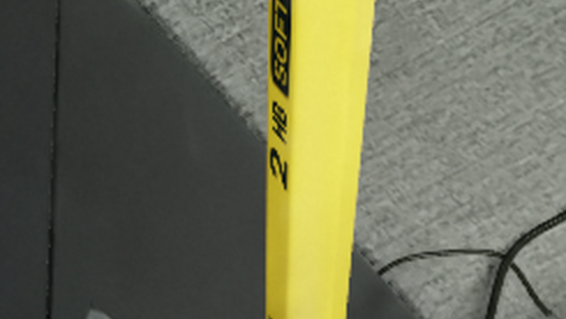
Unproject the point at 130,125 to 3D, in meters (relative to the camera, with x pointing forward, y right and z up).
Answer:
(0.926, -0.110, 0.024)

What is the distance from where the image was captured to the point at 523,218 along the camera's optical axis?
4.705ft

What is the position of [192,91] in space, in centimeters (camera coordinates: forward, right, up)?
(108.4, -7.6, 5.8)

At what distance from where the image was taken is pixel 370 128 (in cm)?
132.1

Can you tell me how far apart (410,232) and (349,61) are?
4.415 feet

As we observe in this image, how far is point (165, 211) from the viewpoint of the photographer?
906 millimetres

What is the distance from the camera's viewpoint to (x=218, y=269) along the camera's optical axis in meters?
0.942

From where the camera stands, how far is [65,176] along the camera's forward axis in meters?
0.794

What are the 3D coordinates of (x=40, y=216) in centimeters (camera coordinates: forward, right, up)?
(74.2, -14.1, -3.3)

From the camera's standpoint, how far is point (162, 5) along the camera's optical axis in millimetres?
1192

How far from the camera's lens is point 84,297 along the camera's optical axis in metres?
0.740

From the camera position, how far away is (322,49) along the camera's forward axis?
0.300 ft

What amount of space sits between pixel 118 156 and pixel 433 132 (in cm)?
52.8

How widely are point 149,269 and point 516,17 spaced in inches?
21.99

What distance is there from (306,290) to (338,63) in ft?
0.093

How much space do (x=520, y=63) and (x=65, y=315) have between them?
0.702m

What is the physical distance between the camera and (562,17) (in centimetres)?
125.4
